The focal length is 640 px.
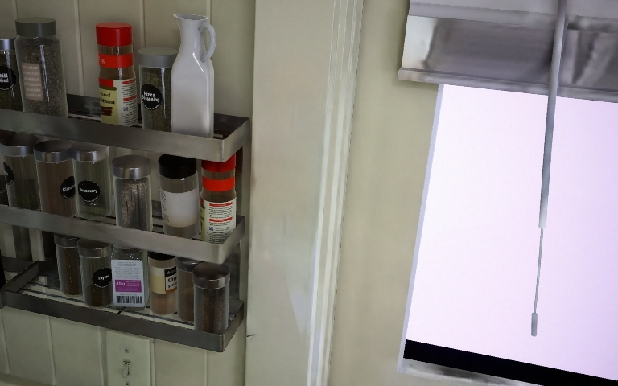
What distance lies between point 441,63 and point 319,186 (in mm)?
206

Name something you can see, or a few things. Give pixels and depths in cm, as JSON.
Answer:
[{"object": "white pitcher", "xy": [191, 79], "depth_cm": 66.8}, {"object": "spice jar", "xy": [40, 65], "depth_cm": 71.6}, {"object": "cinnamon jar", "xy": [61, 170], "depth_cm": 76.7}, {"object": "red capped bottle", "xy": [121, 44], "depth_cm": 71.3}]

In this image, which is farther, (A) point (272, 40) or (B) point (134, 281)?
(B) point (134, 281)

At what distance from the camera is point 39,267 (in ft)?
3.00

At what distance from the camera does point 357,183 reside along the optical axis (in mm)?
873

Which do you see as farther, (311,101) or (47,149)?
(47,149)

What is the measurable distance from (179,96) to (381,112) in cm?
27.6

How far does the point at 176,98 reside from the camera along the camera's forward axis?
0.68 metres

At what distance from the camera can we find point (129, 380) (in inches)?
37.57

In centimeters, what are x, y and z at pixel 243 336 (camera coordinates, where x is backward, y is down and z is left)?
(-87.6, 19.6, 8.9)

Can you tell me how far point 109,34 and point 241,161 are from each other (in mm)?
205

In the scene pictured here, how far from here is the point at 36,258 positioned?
915 mm

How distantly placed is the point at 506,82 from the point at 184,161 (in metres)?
0.38

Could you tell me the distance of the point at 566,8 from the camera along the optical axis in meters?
0.71

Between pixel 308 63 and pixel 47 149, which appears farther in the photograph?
pixel 47 149

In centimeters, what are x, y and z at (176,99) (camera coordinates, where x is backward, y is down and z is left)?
(-67.7, -9.9, 13.9)

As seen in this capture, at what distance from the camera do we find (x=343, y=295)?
3.100ft

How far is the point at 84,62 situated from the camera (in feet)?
2.56
